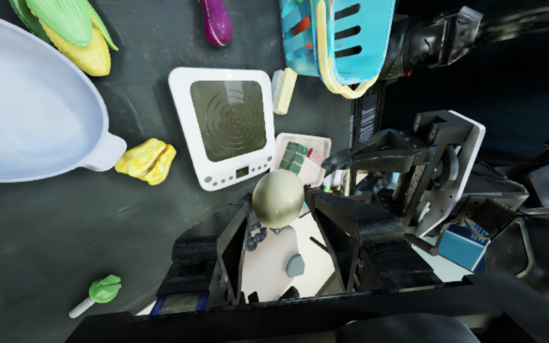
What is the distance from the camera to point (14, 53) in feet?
0.455

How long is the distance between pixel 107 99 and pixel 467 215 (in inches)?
15.70

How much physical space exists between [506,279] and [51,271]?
39.3cm

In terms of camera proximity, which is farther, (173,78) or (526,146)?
(526,146)

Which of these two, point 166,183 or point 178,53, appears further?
point 166,183

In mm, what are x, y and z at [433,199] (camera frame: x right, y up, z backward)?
(169, -30, -171)

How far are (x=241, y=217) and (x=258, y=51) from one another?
29.7 cm

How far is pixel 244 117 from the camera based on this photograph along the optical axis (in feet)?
0.867

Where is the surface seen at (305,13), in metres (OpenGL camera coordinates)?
(0.045, 0.226, -0.230)

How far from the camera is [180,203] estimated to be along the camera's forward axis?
0.895ft

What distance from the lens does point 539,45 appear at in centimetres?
39.4

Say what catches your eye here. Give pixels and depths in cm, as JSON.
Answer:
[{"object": "egg", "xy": [272, 204], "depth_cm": 11.5}, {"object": "teal basket", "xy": [377, 12], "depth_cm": 28.5}, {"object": "white stove", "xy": [230, 142], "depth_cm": 26.2}, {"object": "yellow block", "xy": [289, 75], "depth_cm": 29.7}, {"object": "purple vegetable", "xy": [213, 39], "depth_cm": 21.3}]

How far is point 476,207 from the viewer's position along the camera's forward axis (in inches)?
5.66

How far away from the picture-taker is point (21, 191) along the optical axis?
169 millimetres

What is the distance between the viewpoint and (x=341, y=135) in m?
0.532

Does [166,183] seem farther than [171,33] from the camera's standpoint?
Yes

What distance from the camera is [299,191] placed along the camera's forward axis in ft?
0.417

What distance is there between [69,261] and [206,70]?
30.5 cm
